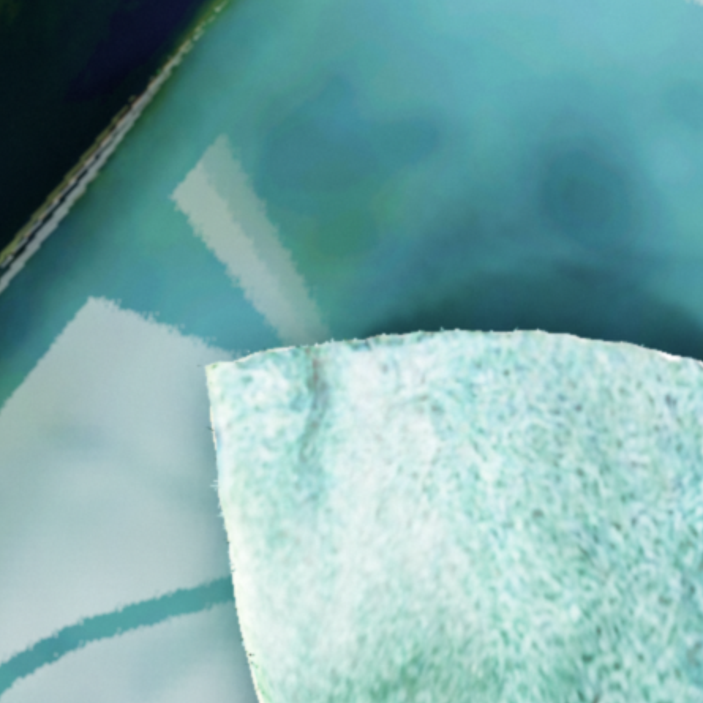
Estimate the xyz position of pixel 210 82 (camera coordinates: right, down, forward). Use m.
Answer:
(-0.016, -0.030, 0.115)

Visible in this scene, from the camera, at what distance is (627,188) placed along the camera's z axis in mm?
108

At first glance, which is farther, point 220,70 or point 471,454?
point 220,70

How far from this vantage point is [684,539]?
81 millimetres

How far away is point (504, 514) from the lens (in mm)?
76

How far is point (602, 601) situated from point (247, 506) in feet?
0.095

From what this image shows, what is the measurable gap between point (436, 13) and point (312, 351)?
5.0cm

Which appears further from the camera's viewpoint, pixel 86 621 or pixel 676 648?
pixel 86 621

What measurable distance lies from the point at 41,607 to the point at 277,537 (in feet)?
0.115

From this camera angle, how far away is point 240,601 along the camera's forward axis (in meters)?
0.084

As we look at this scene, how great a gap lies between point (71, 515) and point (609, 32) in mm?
77

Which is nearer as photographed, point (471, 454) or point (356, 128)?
point (471, 454)

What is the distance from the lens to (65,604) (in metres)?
0.105

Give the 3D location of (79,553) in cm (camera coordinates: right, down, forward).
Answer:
(-2.7, 2.1, 10.6)

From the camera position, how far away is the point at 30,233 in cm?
11.3

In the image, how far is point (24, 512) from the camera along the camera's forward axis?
0.352ft

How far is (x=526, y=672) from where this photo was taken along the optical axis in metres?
0.074

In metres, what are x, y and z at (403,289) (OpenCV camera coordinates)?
(0.006, -0.007, 0.108)

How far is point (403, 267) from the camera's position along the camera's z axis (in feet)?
0.357

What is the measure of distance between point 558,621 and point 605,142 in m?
0.056
